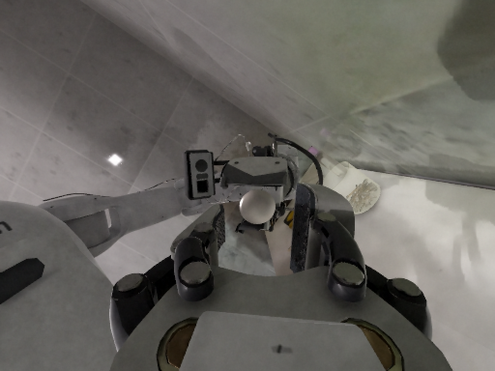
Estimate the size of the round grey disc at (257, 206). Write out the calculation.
Actual span ≈ 3.0 cm
Edges: (239, 206), (275, 206)
Apparent span = 275 - 239 = 36 px
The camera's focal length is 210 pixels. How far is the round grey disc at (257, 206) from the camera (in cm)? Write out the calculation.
Depth = focal length × actual span / apparent span = 210 × 3.0 / 36 = 17.5 cm
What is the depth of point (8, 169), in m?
0.83
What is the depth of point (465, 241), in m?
0.22
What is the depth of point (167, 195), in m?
0.54
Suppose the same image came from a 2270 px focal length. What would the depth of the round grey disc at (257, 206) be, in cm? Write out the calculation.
Depth = focal length × actual span / apparent span = 2270 × 3.0 / 36 = 189.2 cm
